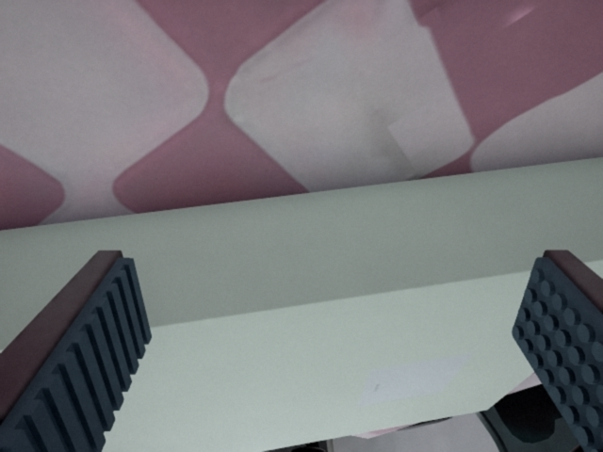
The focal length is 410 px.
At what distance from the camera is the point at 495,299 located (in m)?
0.178

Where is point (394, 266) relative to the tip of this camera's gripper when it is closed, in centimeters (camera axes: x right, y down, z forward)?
(3.0, 0.7, 6.2)

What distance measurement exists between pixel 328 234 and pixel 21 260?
0.125 m

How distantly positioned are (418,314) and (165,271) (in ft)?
0.352

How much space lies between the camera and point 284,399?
238 mm

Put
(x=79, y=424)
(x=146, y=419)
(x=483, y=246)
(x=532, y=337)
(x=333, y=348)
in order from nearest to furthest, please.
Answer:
(x=79, y=424), (x=532, y=337), (x=483, y=246), (x=333, y=348), (x=146, y=419)

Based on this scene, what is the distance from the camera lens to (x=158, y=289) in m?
0.157

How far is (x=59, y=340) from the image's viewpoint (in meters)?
0.064

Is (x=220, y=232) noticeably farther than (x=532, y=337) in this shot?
Yes

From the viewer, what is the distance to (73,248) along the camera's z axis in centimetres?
17.0

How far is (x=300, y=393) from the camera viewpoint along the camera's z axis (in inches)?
9.19

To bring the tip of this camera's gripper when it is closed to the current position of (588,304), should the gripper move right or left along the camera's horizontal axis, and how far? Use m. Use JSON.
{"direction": "right", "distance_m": 0.043}

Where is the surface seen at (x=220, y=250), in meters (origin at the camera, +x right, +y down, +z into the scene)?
(-0.033, 0.010, 0.169)

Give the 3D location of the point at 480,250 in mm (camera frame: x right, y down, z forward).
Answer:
(74, 10, 169)

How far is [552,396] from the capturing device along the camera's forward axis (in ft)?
0.258

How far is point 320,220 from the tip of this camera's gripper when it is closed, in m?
0.078

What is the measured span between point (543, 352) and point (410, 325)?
10.3 cm

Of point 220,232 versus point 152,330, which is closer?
point 152,330

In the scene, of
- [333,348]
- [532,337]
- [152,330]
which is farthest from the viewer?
[333,348]

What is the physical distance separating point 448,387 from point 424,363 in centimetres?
6.6

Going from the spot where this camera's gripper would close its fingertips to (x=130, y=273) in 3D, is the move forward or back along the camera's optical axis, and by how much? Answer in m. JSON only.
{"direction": "back", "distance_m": 0.018}

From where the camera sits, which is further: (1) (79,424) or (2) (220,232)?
(2) (220,232)

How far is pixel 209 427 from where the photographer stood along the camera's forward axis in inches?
10.07

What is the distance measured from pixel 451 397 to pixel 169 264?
239 millimetres

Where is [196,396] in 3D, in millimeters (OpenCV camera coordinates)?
(-54, 87, 210)

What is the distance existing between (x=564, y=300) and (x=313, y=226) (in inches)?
4.37

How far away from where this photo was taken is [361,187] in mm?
191
